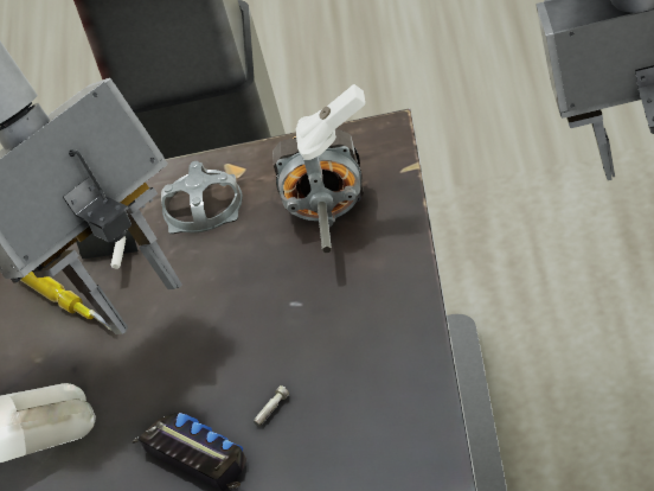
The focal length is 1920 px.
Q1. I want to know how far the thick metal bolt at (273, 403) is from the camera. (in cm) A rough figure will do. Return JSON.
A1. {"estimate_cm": 153}

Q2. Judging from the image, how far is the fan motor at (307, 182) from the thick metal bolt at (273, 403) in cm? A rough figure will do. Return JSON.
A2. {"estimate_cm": 22}

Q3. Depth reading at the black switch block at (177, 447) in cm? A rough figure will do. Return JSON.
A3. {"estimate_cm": 150}

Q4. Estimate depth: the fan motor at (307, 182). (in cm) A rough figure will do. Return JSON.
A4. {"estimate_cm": 166}

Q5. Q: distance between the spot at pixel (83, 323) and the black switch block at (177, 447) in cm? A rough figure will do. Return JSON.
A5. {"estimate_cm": 20}

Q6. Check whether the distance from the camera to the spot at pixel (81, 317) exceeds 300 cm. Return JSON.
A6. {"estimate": false}

